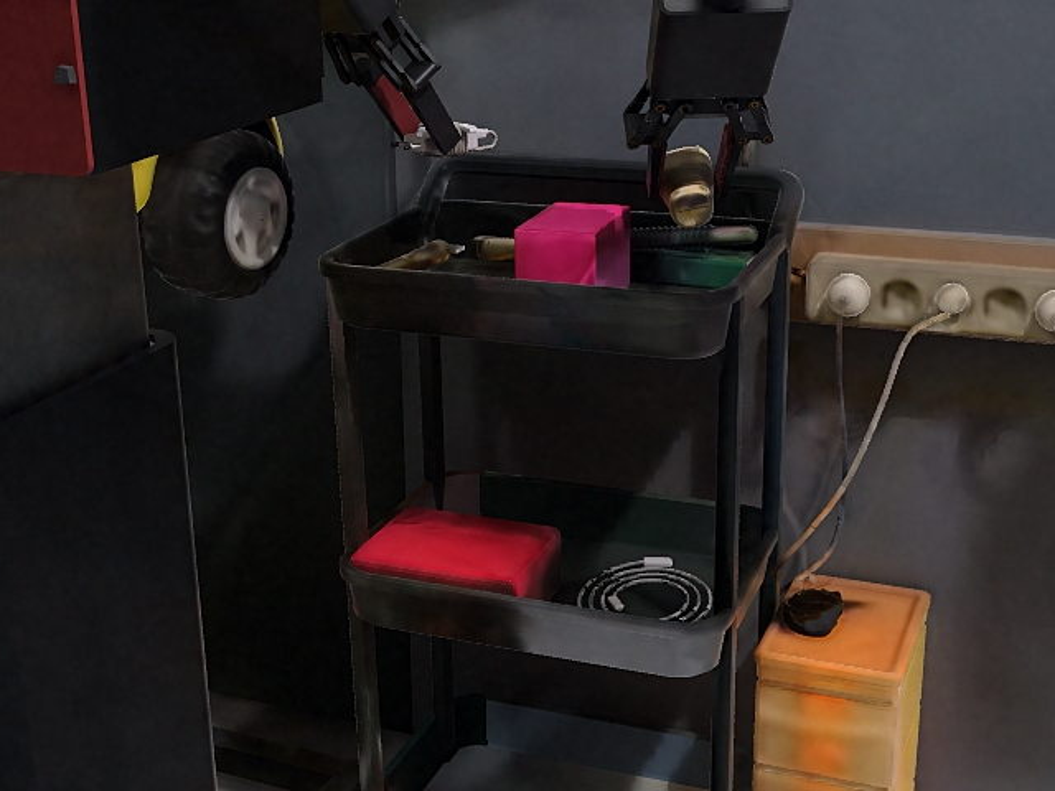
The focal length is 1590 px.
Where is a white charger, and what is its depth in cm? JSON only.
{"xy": [468, 135], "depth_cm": 140.7}
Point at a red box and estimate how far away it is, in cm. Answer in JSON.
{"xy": [549, 575], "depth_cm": 148.0}
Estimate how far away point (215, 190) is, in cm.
145.7
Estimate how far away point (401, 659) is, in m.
1.85
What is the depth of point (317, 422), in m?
1.78
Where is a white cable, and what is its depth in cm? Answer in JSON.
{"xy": [656, 562], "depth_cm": 154.8}
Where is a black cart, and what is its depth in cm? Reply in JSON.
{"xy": [472, 732], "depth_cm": 177.0}
